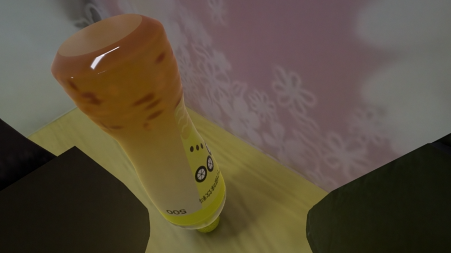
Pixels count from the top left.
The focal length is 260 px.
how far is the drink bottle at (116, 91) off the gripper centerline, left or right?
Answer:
left 53 mm
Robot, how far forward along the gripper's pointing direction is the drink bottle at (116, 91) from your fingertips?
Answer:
~51 mm
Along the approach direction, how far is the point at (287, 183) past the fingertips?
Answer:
~194 mm
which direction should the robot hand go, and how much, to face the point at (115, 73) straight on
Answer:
left 52 mm, up 42 mm
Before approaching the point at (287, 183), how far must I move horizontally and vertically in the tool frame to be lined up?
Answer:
right 81 mm, down 90 mm
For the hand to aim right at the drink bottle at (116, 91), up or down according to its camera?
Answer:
up
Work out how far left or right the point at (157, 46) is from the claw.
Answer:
left 34 mm
